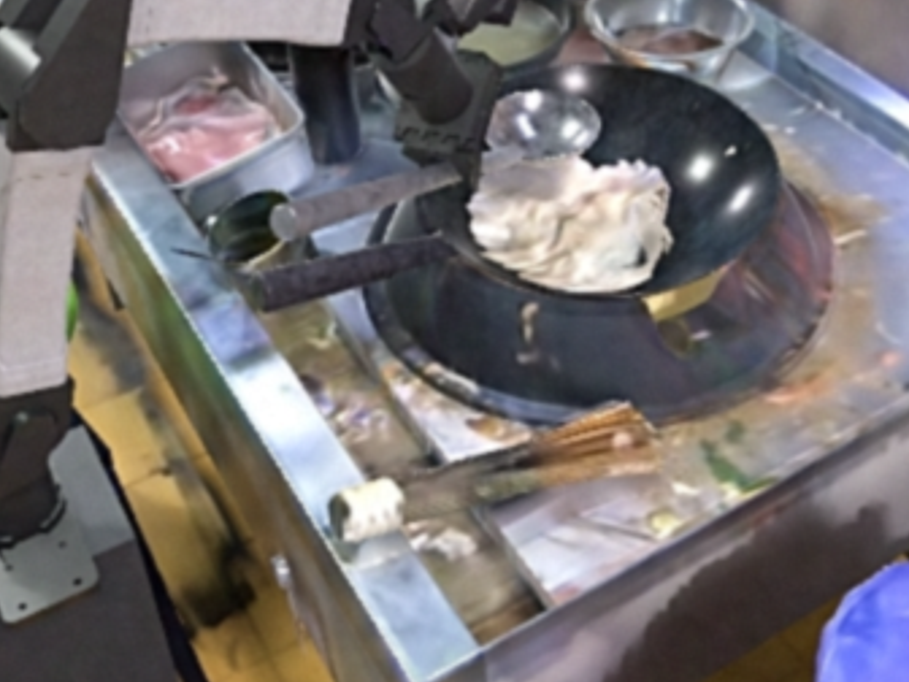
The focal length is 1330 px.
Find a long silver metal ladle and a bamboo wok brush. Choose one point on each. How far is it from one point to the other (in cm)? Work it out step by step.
Long silver metal ladle: at (553, 125), depth ≈ 143.7 cm
Bamboo wok brush: at (426, 493), depth ≈ 106.9 cm
Offset in the image plane ≈ 32.0 cm
Depth offset = 143.7 - 106.9 = 36.8 cm
Distance = √(offset in the image plane² + depth offset²) = √(32.0² + 36.8²) = 48.8 cm
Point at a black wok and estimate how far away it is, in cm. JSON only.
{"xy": [631, 115], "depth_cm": 150.3}
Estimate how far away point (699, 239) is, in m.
1.386
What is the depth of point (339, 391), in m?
1.300
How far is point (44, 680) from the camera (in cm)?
104.9
